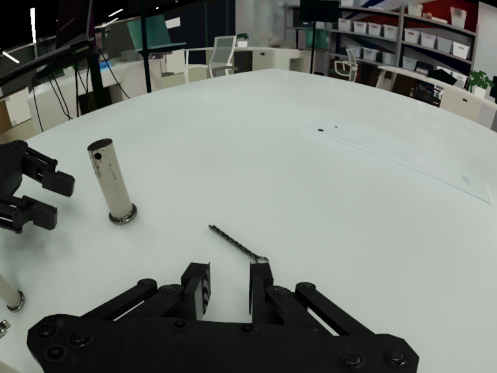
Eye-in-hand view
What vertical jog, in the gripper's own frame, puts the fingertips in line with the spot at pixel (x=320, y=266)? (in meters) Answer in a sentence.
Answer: The up/down offset of the spot at pixel (x=320, y=266) from the tool axis, in the end effector's frame, is 0.01 m down.
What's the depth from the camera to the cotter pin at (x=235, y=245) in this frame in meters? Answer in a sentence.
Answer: The range from the camera to the cotter pin at (x=235, y=245) is 0.15 m.
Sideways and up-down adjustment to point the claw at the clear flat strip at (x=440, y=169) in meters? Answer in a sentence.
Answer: In the wrist camera view, aligning the jaws with the clear flat strip takes a move of 0.25 m to the right and 0.05 m up.
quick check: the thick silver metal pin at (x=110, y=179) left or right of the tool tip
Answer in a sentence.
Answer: Compared with the jaws, the thick silver metal pin at (x=110, y=179) is off to the left.
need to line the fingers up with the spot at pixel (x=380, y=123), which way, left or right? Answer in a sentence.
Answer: To grasp the spot at pixel (x=380, y=123), the jaws have to slide right.
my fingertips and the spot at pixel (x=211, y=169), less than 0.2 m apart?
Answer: yes
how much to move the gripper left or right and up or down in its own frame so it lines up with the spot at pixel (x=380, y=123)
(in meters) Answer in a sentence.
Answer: Aligning the claw with the spot at pixel (x=380, y=123) in the tool frame takes 0.25 m to the right and 0.13 m up.
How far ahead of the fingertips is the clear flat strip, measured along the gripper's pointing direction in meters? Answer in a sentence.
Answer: In the pointing direction, the distance still to close between the jaws and the clear flat strip is 0.14 m.
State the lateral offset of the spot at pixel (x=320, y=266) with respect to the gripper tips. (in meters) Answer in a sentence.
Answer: Measured sideways from the fingers, the position of the spot at pixel (x=320, y=266) is 0.05 m to the right.
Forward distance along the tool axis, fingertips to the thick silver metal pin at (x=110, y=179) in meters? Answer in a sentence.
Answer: The forward distance from the fingertips along the tool axis to the thick silver metal pin at (x=110, y=179) is 0.05 m.
